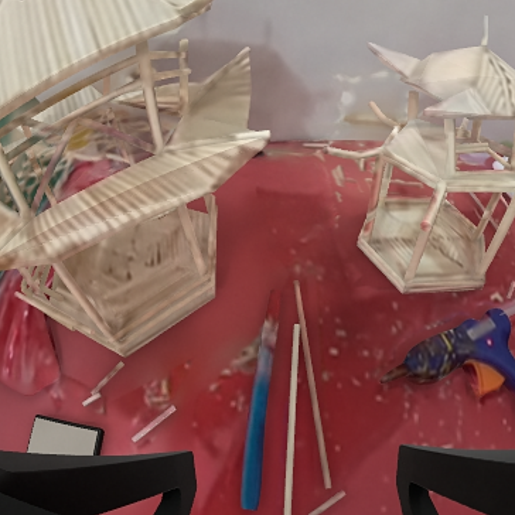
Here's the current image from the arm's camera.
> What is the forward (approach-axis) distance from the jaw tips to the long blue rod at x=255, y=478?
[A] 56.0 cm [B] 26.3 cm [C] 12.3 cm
[C] 12.3 cm
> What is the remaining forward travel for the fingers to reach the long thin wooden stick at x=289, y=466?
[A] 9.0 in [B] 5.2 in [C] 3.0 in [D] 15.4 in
[B] 5.2 in
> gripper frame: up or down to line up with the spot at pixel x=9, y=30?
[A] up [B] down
[A] up
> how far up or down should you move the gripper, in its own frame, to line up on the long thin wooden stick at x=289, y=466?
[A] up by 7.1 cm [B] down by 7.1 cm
[B] down by 7.1 cm
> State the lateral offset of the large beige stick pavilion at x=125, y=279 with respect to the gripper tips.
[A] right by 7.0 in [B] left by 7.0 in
[B] left by 7.0 in
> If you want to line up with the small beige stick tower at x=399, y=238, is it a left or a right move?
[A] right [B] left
[A] right
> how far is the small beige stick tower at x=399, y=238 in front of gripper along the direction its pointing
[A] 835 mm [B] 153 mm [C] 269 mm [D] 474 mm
[C] 269 mm
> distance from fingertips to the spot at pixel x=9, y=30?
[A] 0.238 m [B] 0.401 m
[A] 0.238 m
